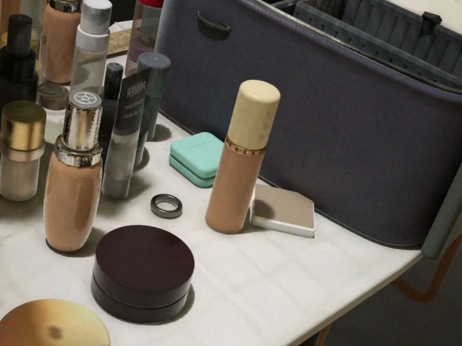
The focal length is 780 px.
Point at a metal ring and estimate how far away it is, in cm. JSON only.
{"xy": [159, 196], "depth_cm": 67.7}
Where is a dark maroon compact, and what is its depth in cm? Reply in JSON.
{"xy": [150, 261], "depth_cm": 56.4}
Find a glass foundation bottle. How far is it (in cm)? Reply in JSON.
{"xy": [82, 185], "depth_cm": 56.1}
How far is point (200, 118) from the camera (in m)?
0.766
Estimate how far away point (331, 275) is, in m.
0.651
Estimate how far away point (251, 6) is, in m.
0.685
